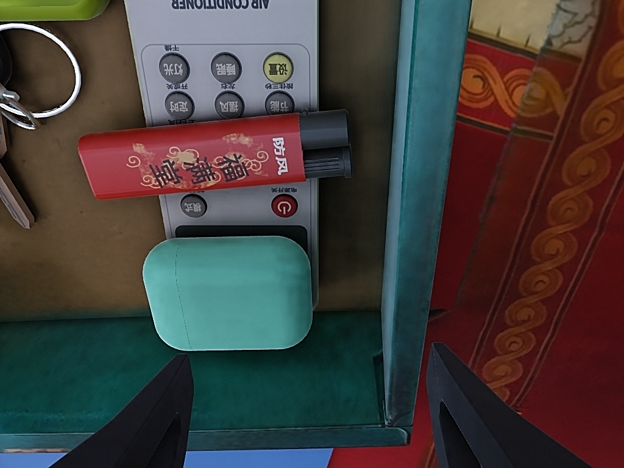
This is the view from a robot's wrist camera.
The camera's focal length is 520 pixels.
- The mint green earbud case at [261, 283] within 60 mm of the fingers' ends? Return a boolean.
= True
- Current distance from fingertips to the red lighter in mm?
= 74
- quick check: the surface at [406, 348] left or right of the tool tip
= right
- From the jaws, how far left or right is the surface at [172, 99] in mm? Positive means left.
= 41
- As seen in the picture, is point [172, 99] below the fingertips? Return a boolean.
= False
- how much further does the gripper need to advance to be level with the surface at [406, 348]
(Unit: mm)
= 17
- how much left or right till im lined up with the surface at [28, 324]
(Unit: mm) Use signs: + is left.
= 120
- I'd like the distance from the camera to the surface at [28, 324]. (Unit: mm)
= 220
